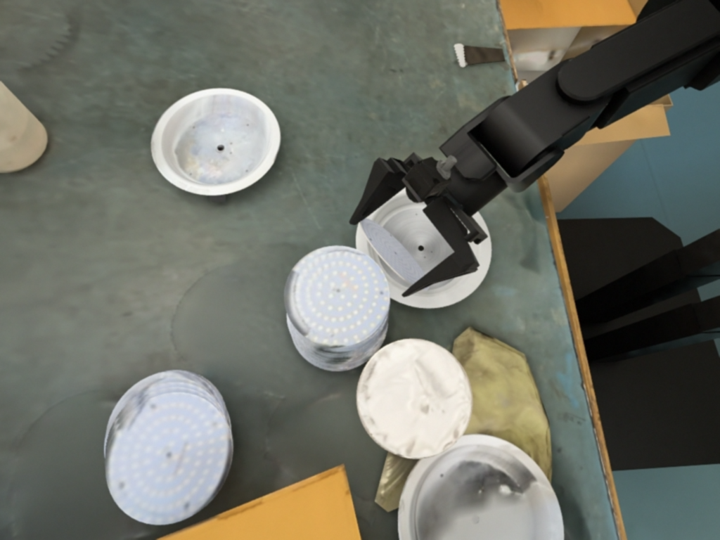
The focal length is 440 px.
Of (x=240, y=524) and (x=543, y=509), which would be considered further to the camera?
(x=543, y=509)

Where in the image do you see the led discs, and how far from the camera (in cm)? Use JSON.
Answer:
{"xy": [151, 384], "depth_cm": 42.8}

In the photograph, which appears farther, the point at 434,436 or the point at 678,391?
the point at 678,391

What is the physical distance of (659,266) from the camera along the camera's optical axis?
77.9 cm

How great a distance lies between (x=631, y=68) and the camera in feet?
1.215

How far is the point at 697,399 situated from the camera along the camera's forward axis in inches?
39.84

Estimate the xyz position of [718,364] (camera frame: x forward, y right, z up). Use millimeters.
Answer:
(1042, 853, -225)

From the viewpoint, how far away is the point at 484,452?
47.2 centimetres

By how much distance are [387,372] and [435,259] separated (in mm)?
192

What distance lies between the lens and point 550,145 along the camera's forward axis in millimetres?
379

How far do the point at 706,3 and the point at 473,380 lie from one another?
0.413 meters

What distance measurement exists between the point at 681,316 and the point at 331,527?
0.699 meters

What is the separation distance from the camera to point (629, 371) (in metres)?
1.024

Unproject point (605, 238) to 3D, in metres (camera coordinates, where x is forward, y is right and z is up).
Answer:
(1.140, 0.638, 0.083)

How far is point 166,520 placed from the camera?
0.377 metres

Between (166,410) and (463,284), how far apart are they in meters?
0.347

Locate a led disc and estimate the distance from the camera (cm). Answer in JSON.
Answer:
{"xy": [151, 444], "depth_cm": 39.6}

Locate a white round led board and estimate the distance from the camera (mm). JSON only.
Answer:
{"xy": [380, 235], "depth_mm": 507}

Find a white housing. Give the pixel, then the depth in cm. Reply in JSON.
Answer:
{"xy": [238, 152], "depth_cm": 59.6}

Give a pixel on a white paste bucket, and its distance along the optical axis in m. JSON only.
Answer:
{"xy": [426, 387], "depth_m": 0.417}

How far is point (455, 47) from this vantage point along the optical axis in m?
0.691

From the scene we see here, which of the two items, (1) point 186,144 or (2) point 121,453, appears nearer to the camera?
(2) point 121,453
